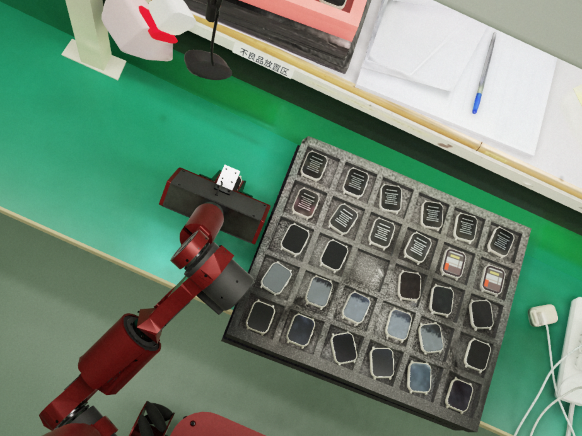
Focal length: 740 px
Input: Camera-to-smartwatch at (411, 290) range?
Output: 4.0 feet
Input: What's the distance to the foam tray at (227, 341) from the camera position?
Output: 4.0 feet
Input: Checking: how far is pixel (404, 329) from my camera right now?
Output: 4.0 feet
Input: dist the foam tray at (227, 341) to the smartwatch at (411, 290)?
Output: 1.0 feet
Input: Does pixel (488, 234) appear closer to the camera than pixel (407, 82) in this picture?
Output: No
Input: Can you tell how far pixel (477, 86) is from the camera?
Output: 3.7 feet
